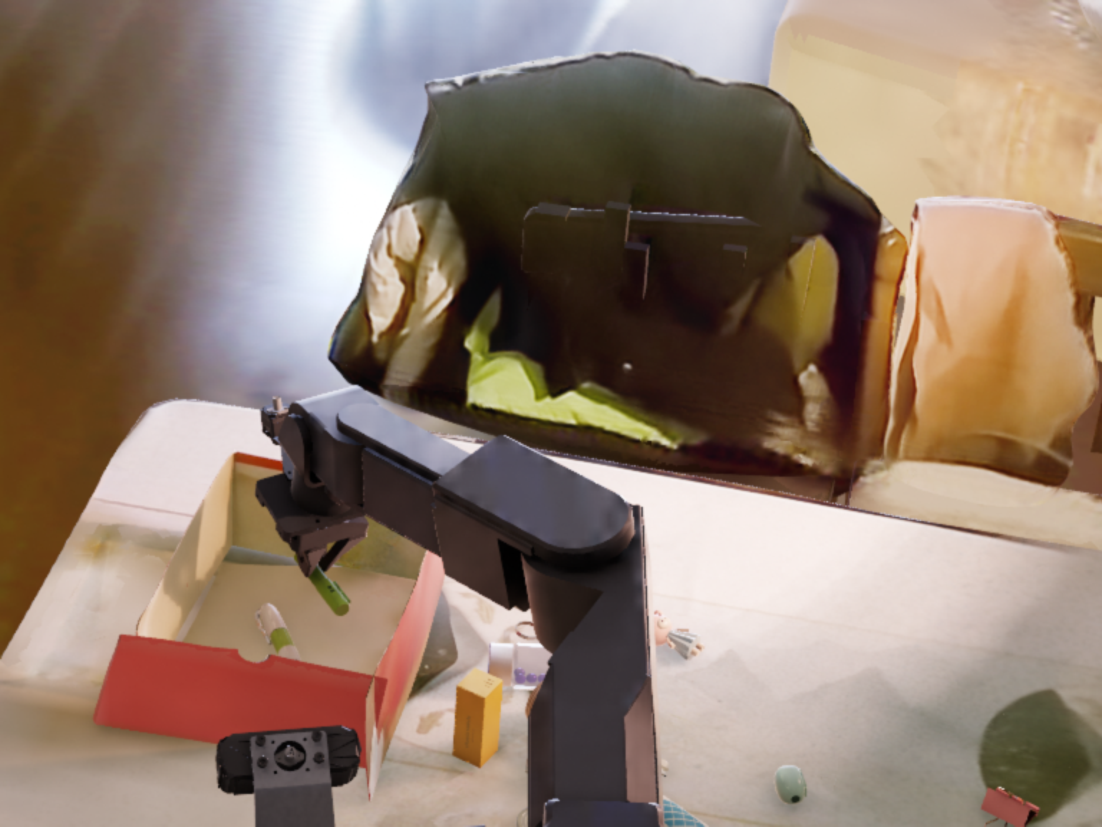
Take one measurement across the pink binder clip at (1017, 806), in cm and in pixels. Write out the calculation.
Real size ~ 4.9 cm
Edge pixels: (981, 806), (1038, 806)
Apparent size = 1038 - 981 = 57 px
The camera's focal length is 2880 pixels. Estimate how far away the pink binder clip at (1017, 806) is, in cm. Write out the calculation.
Depth = focal length * real size / apparent size = 2880 * 4.9 / 57 = 247.6 cm
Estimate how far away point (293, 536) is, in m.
2.440
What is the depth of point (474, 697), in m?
2.406
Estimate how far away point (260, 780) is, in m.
1.891
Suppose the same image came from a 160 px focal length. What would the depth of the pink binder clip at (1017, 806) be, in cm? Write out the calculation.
Depth = focal length * real size / apparent size = 160 * 4.9 / 57 = 13.8 cm
